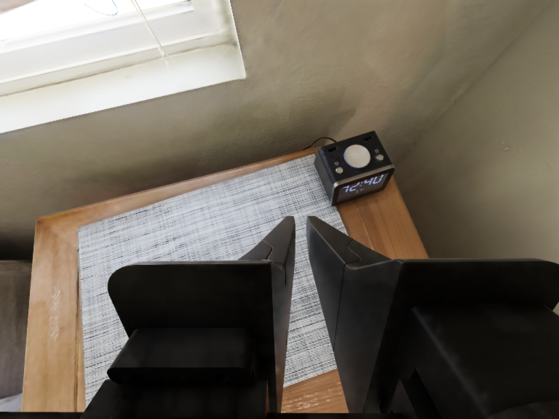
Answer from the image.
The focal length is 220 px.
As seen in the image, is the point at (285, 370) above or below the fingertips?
Below

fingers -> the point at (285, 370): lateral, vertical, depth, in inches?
0.1 inches left; 11.1 inches down; 3.5 inches forward

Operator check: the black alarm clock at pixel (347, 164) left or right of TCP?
Right

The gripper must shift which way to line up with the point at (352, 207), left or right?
Right

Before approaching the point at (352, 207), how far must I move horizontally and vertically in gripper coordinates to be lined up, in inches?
4.5 inches right; 3.8 inches down

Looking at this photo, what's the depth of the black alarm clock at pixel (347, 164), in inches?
12.7 inches

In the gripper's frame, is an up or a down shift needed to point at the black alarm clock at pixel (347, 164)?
Down

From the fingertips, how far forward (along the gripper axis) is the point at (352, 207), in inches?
9.7 inches

